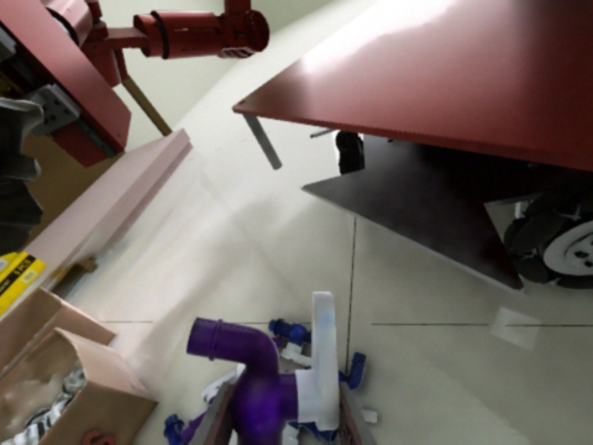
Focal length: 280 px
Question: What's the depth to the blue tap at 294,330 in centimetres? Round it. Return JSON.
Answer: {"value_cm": 40}

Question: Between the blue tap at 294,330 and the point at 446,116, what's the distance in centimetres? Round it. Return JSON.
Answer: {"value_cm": 32}

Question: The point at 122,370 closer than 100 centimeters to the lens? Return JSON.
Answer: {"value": true}

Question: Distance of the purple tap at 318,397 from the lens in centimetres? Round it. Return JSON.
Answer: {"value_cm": 13}

